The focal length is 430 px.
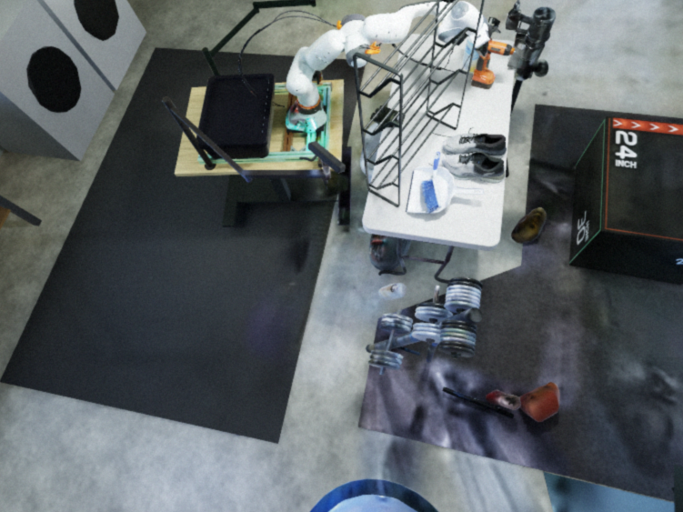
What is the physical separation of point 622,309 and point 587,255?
1.300ft

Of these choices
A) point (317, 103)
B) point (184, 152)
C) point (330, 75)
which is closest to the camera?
point (317, 103)

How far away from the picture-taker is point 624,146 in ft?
7.883

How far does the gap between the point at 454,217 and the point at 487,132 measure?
1.638 feet

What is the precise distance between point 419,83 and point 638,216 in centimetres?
132.9

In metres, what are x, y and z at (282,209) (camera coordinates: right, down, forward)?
(-0.418, -0.327, 3.068)

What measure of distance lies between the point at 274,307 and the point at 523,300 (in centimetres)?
154.7

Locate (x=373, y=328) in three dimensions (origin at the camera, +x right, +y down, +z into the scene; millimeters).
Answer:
(196, 450, 2679)

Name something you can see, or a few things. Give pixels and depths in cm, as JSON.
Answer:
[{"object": "black rack", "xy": [391, 78], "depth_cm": 131.0}, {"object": "grey shoe", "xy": [491, 174], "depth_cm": 195.3}]

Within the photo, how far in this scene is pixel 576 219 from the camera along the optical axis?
2701 mm

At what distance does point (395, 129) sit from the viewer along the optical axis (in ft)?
7.149

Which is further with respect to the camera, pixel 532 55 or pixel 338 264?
pixel 338 264

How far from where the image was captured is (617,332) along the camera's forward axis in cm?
249.3

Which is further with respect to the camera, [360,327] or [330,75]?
[330,75]

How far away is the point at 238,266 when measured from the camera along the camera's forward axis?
293.4 centimetres

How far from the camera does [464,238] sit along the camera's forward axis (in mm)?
1914

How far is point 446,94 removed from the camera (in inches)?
87.74

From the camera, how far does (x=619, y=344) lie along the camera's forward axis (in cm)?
246.7
